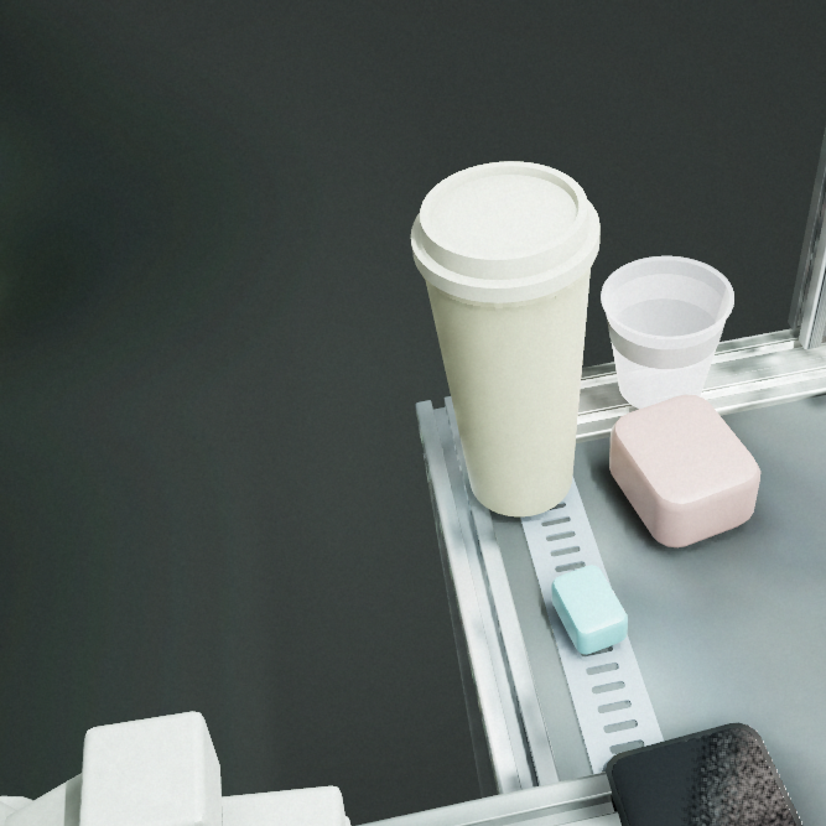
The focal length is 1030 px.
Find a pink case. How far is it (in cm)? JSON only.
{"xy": [661, 453], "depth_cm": 55.6}
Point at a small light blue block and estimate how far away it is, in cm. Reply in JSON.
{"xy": [593, 628], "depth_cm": 51.1}
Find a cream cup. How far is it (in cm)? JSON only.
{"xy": [493, 320], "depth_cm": 46.5}
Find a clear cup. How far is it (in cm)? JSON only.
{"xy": [658, 341], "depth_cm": 57.7}
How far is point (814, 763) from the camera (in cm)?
48.5
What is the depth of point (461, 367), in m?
0.502
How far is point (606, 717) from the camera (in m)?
0.506
